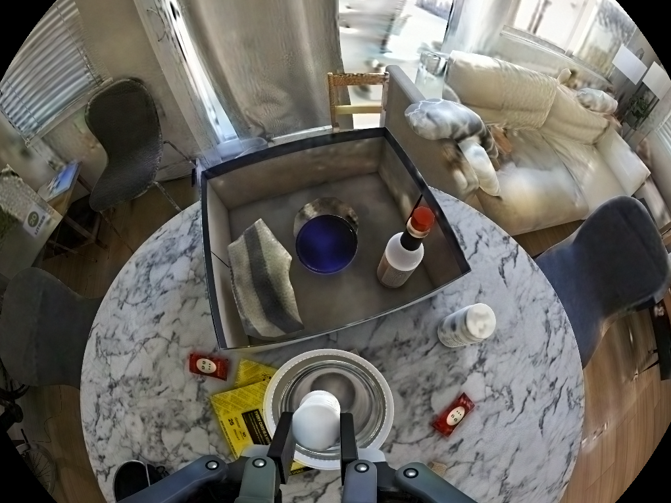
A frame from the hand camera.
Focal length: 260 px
Would you say the red capped bottle at x=410, y=248 sits under 0.48 m away from the camera? Write 1 for yes and 0 for no.

1

Which one is more in the foreground, the striped cloth at x=266, y=310 or the white rounded container at x=309, y=418?

white rounded container

Would the point at x=348, y=262 be farther from the viewpoint than the chair at x=130, y=136? Write 1 for yes and 0 for no.

0

So how far away from us is the blue lid at x=320, y=236 in this picture? Measure in metres. Digits only.

0.360

